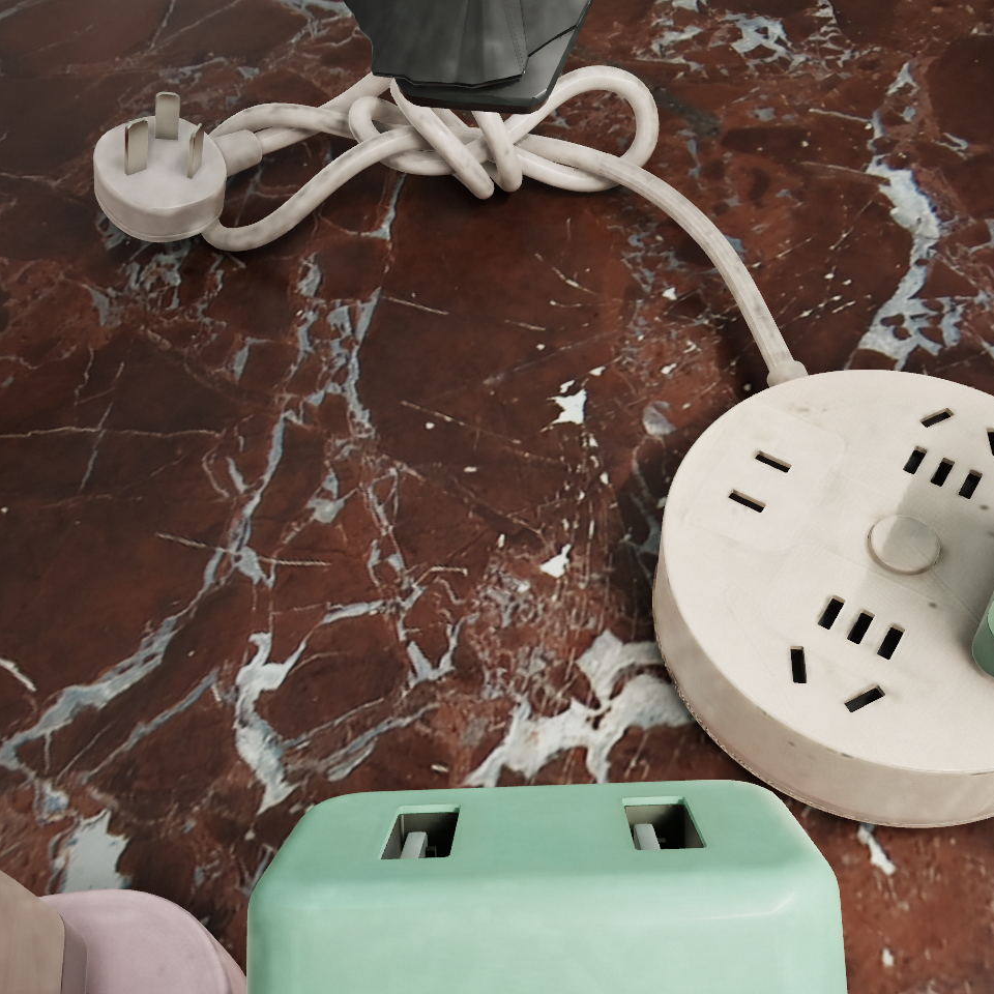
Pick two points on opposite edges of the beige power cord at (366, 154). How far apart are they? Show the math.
True size ≈ 16.2 cm
Edge pixels: (94, 182), (658, 126)
Size in the image = sqrt((658 - 94)^2 + (182 - 126)^2) = 567 px
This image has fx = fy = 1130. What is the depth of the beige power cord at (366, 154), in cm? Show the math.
Depth = focal length * true size / size in the image = 1130 * 16.2 / 567 = 32.3 cm
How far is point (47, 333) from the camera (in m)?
0.32
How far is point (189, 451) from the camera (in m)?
0.29
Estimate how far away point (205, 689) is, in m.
0.25
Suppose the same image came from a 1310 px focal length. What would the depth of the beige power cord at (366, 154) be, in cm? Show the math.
Depth = focal length * true size / size in the image = 1310 * 16.2 / 567 = 37.4 cm
